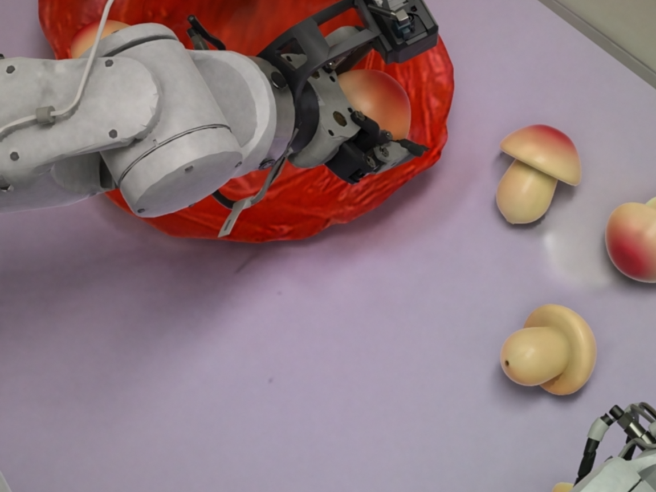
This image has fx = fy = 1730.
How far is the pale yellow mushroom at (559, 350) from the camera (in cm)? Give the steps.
True size ≈ 6.5 cm
Edge pixels: (509, 336), (595, 360)
Size in pixels = √((595 − 509)² + (360 − 336)²) = 89 px
Distance from the camera = focal length × true size / size in pixels = 1730 × 6.5 / 89 = 126.3 cm
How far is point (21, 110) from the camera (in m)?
1.011
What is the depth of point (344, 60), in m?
1.236
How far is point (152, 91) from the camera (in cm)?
100.1
